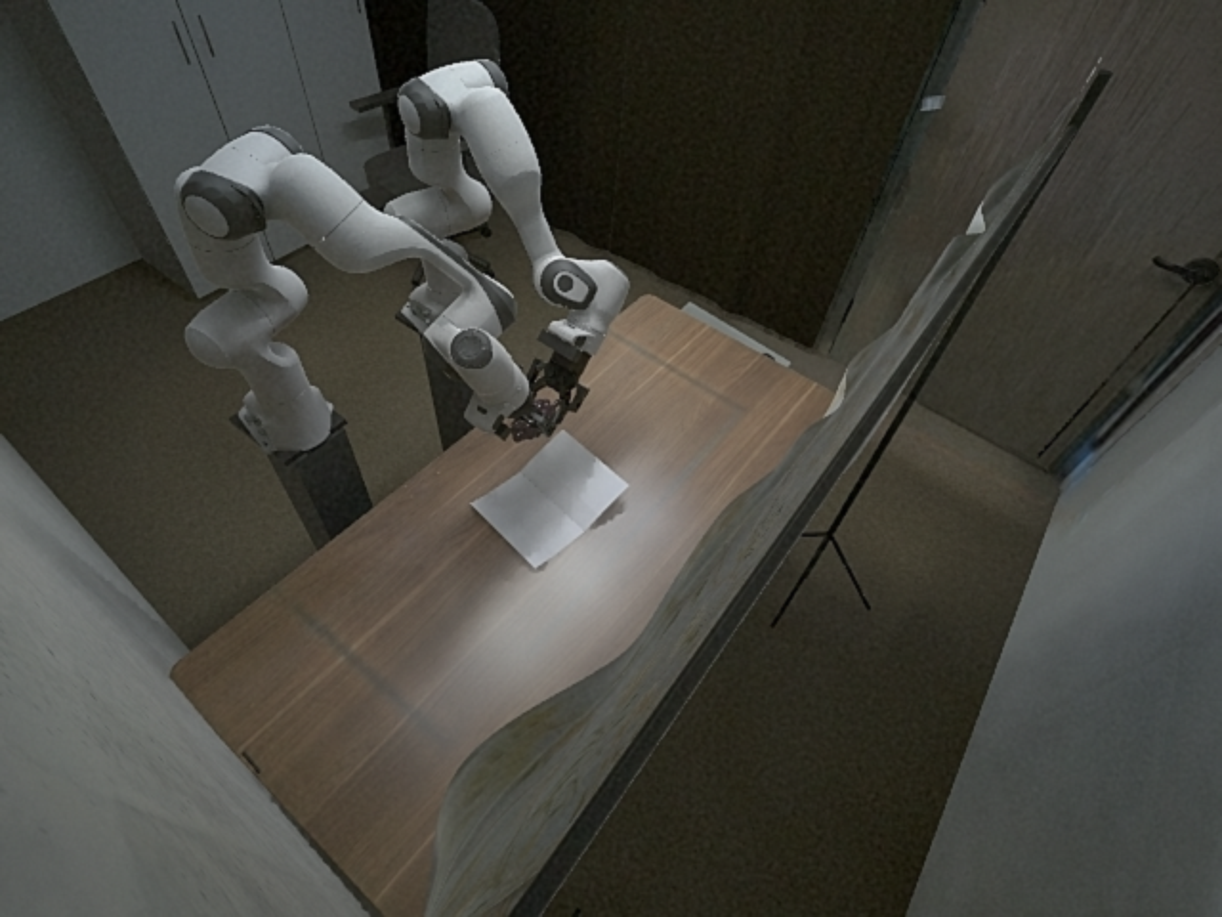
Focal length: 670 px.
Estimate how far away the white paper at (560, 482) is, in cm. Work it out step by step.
Actual size ~ 27.3 cm
Endpoints: (505, 538), (591, 452)
Size in pixels = sqrt((591 - 505)**2 + (538 - 452)**2) = 122 px
Depth = focal length * actual size / size in pixels = 670 * 27.3 / 122 = 149.9 cm
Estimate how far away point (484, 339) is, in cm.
108.9
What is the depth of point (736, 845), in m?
1.865
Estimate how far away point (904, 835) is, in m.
1.908
